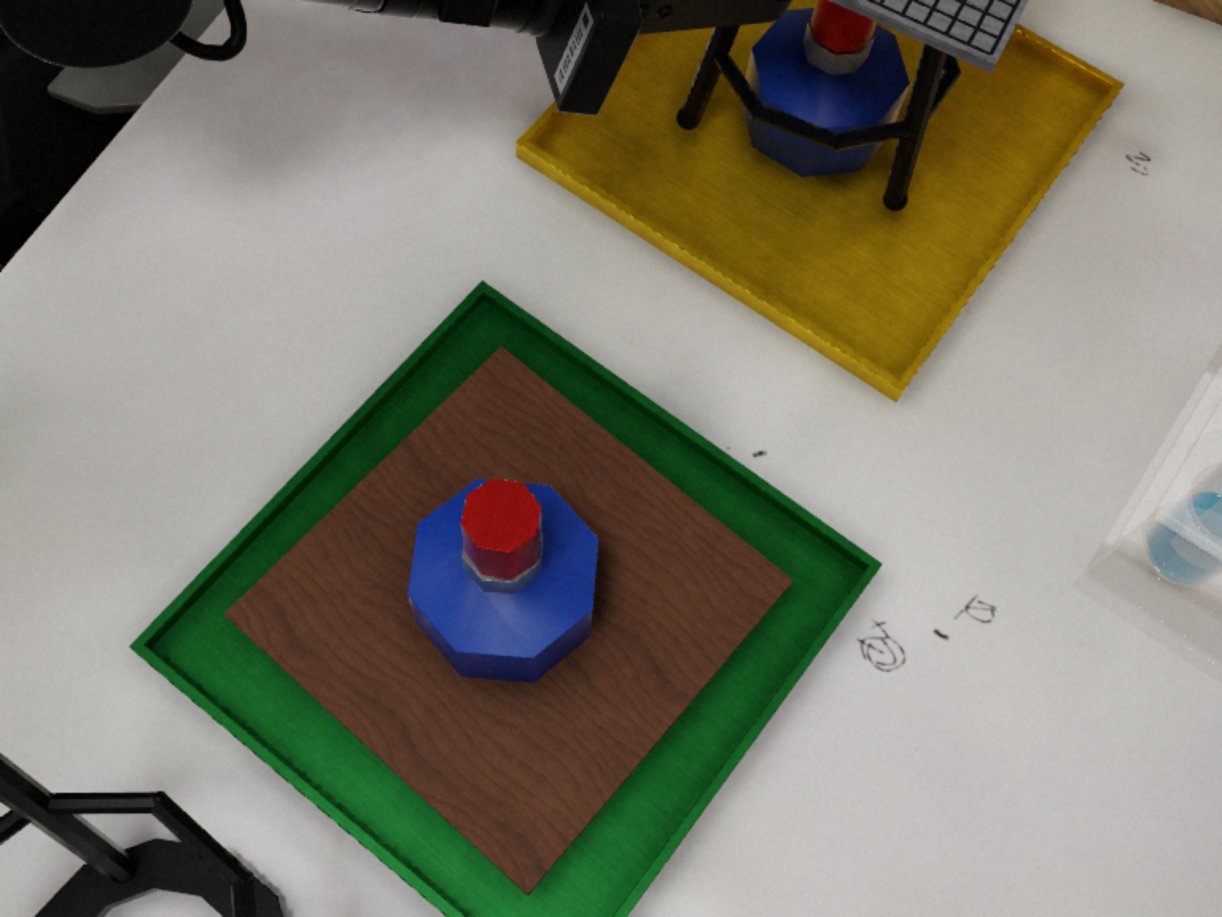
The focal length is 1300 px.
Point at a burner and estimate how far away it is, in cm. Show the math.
Pixel: (486, 613)
Opposite edges: (410, 573), (594, 588)
Apparent size = sqrt((594 - 410)^2 + (588 - 573)^2) = 185 px
True size: about 6.4 cm
Distance = focal length * true size / apparent size = 1300 * 6.4 / 185 = 45.0 cm
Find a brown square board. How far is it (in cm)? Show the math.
Pixel: (373, 661)
Opposite edges: (375, 755), (645, 463)
Apparent size = sqrt((645 - 375)^2 + (755 - 463)^2) = 398 px
True size: about 14.9 cm
Distance = focal length * true size / apparent size = 1300 * 14.9 / 398 = 48.7 cm
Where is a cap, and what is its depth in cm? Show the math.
Pixel: (502, 537)
Opposite edges: (461, 522), (540, 535)
Apparent size = sqrt((540 - 461)^2 + (535 - 522)^2) = 80 px
True size: about 2.5 cm
Distance = focal length * true size / apparent size = 1300 * 2.5 / 80 = 40.6 cm
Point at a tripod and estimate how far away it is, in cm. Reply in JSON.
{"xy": [925, 86], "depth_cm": 50.4}
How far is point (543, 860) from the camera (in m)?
0.449
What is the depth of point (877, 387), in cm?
53.6
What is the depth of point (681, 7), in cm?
48.1
